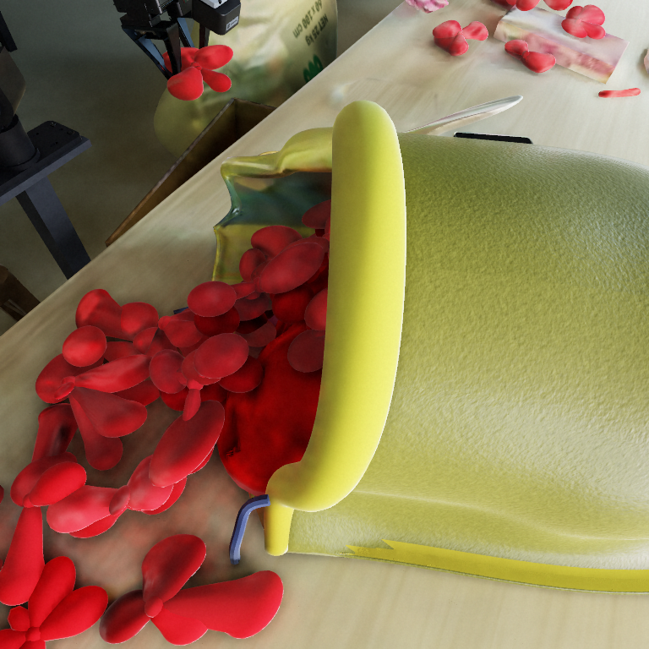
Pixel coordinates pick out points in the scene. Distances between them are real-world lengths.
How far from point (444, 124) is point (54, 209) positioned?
0.654 m

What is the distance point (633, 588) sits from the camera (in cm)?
42.7

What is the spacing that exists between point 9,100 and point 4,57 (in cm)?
5.7

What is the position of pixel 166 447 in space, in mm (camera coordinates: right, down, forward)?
(-139, 108, 382)

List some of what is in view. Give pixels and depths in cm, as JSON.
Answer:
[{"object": "red petaled decoration", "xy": [182, 439], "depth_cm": 38.2}, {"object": "red lobed decoration", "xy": [100, 515], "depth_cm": 38.6}]

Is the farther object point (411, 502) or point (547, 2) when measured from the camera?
point (547, 2)

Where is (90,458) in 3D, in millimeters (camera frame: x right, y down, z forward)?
(-228, 131, 425)

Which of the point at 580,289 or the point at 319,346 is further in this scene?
the point at 319,346

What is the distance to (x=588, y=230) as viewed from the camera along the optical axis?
1.001 feet

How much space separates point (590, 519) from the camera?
323mm

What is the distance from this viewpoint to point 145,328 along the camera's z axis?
1.668ft

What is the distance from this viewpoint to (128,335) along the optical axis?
1.669 feet

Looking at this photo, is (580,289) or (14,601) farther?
(14,601)

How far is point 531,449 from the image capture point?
0.296m

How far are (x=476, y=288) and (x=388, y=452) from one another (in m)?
0.126

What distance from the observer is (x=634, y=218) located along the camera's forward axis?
0.317m

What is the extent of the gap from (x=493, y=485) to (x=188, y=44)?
629 mm

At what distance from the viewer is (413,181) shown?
31.0cm
